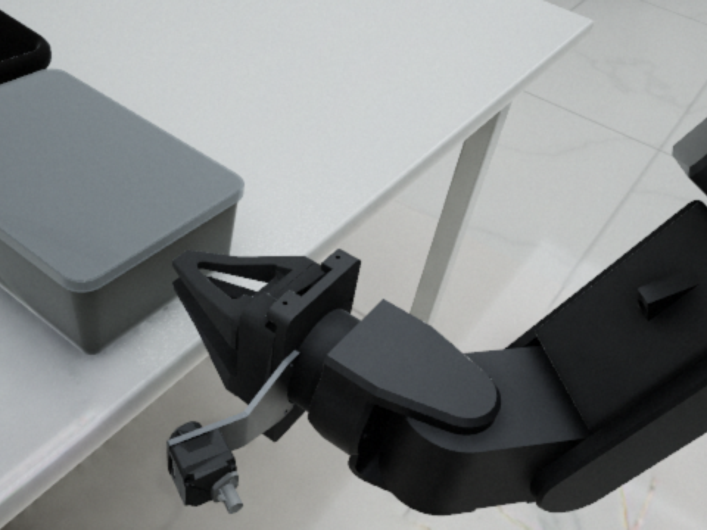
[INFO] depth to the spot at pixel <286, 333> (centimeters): 34.6
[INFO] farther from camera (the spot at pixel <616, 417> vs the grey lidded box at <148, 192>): grey lidded box at <148, 192>
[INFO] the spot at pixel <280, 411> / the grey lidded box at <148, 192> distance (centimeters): 17.2
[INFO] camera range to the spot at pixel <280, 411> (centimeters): 38.2
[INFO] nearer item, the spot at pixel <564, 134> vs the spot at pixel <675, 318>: spot at pixel <675, 318>
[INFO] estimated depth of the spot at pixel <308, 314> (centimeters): 35.8
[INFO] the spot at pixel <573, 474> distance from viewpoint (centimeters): 34.2
